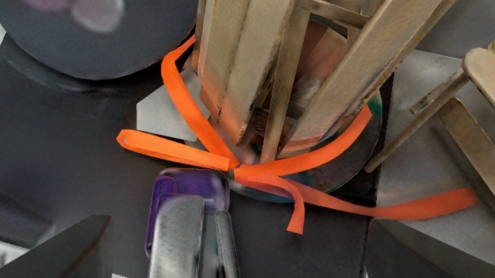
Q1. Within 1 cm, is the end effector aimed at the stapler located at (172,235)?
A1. No.

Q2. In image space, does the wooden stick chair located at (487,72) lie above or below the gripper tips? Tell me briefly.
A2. The wooden stick chair located at (487,72) appears above the gripper tips in the photo.

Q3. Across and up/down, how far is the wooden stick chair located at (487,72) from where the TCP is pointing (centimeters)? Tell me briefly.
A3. Just 7 cm to the right and 2 cm up.

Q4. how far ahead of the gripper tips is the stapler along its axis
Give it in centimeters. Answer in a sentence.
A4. It's 4 cm.

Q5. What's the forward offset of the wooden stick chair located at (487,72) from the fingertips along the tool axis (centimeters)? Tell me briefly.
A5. The wooden stick chair located at (487,72): 5 cm.

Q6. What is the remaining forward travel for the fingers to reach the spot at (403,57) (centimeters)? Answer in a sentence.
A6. I'd say 4 cm.

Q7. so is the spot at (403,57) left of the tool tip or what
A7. No.

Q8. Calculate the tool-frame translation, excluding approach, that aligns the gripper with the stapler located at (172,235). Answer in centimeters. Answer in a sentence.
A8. The in-plane displacement from the gripper axis to the stapler located at (172,235) amounts to 1 cm to the left and 2 cm down.

